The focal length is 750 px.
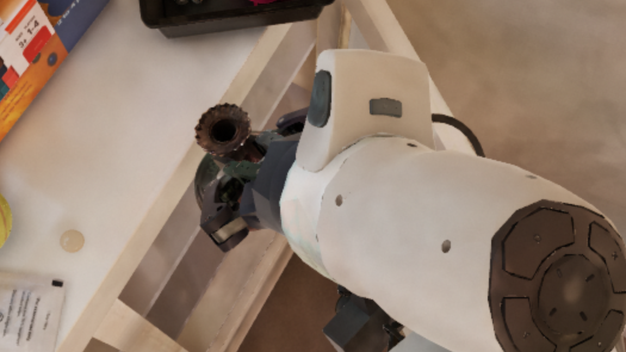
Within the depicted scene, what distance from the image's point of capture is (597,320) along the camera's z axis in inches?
11.49

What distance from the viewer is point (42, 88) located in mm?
666

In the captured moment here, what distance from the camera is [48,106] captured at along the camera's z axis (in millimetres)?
661

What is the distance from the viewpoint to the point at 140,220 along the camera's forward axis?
630 mm

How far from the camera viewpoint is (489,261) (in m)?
0.280

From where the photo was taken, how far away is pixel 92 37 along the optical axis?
0.684 meters

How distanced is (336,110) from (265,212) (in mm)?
103

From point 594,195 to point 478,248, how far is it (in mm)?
1007

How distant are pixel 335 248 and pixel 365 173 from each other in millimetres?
40

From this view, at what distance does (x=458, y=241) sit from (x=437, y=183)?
0.036 m

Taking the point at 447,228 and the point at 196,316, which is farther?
the point at 196,316

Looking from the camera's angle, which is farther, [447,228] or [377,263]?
[377,263]

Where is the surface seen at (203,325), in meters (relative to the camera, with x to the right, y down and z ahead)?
(-0.232, 0.314, 1.574)

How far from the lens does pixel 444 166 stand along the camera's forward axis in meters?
0.327

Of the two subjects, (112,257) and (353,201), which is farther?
(112,257)

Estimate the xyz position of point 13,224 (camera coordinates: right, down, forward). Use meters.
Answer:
(-0.252, 0.041, 0.625)

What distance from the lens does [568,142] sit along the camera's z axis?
1.110 metres
